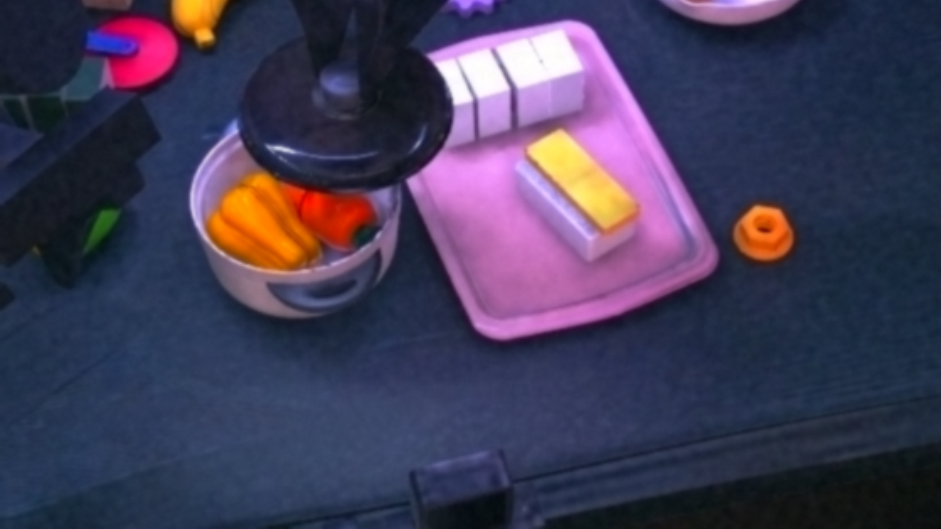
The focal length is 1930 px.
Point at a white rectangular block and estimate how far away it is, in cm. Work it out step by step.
Pixel: (568, 78)
Edges: (549, 32), (572, 112)
Apparent size = sqrt((572 - 549)**2 + (112 - 32)**2) = 83 px
Real size ~ 5.1 cm
Depth = focal length * real size / apparent size = 1930 * 5.1 / 83 = 118.6 cm
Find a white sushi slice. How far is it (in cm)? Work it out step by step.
Pixel: (487, 69)
Edges: (477, 52), (498, 132)
Apparent size = sqrt((498 - 477)**2 + (132 - 52)**2) = 83 px
Real size ~ 5.0 cm
Depth = focal length * real size / apparent size = 1930 * 5.0 / 83 = 116.3 cm
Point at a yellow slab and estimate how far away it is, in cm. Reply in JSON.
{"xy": [579, 187], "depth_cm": 109.9}
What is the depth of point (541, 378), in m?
1.053
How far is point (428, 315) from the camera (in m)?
1.081
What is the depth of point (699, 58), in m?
1.215
